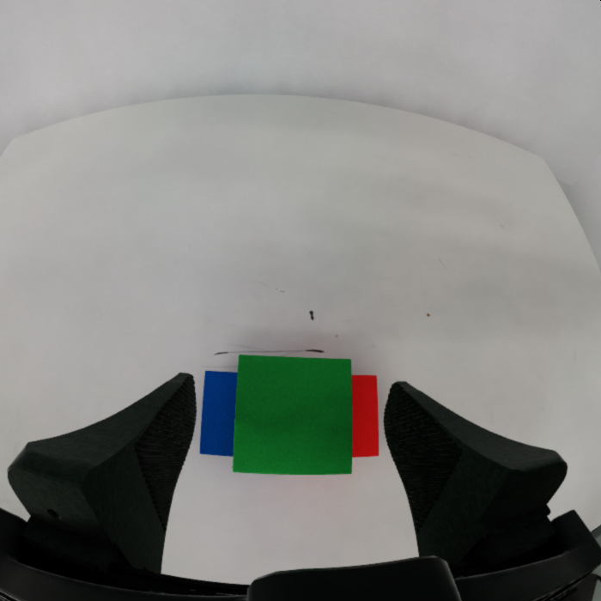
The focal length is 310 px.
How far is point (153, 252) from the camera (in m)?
0.26
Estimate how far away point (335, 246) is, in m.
0.27
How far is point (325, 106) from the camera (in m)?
0.35
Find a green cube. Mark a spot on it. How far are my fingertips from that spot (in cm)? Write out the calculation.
Where the fingertips would meet: pixel (293, 405), depth ≈ 11.4 cm
Green cube: pixel (287, 401), depth ≈ 12.5 cm
Ahead = object depth − fingertip depth = 12.5 − 11.4 = 1.1 cm
Right of the fingertips ≈ -0.2 cm
Down from the fingertips ≈ 0.1 cm
Distance = √(ahead² + right² + down²) = √(1.1² + (-0.2)² + 0.1²) = 1.1 cm
